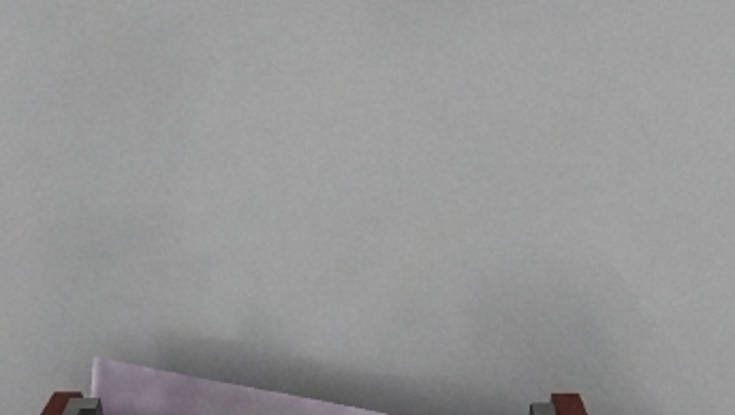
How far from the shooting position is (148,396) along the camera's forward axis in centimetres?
14.5

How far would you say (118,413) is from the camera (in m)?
0.145

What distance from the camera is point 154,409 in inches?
5.65

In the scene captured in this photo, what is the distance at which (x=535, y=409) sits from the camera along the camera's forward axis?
109mm

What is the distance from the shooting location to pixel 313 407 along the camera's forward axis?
0.145 metres

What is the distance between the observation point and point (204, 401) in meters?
0.143

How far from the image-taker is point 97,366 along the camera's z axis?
15.2 cm

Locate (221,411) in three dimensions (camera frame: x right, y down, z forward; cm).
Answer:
(-2.5, 3.5, 14.2)

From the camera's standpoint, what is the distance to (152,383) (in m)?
0.146

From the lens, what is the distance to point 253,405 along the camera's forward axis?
0.470 feet
